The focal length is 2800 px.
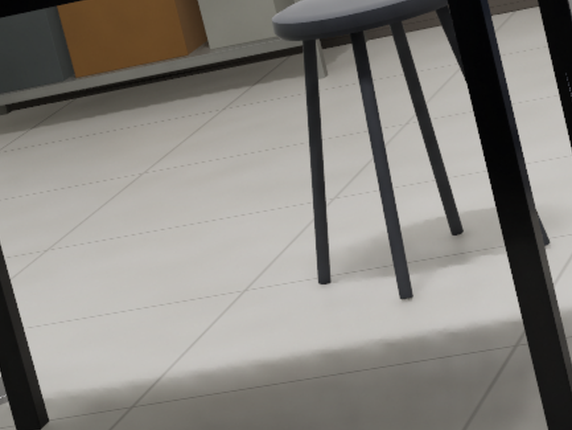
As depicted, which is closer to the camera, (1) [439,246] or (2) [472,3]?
(2) [472,3]

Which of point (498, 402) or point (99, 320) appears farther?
point (99, 320)

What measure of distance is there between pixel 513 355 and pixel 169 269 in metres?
1.224

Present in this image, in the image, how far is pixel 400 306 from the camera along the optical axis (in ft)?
14.372

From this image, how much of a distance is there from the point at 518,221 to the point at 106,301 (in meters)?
1.644

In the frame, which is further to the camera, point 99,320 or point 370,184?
point 370,184

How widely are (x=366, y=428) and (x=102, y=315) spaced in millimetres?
1131

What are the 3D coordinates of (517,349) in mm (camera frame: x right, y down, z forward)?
(329, 192, 3976)

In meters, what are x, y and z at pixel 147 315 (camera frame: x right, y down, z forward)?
(-0.235, 0.170, 4.743)

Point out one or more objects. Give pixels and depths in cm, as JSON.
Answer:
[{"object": "stool", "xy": [346, 11], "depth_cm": 435.9}]

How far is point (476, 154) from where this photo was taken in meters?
5.377

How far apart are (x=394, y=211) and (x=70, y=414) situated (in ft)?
1.993

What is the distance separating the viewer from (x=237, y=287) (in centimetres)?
478.0

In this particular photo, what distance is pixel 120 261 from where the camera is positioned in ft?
17.134

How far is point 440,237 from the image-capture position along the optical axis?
4.771m

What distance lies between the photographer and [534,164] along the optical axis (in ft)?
16.912

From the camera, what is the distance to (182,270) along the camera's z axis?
501.5 cm

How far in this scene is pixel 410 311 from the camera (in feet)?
14.221
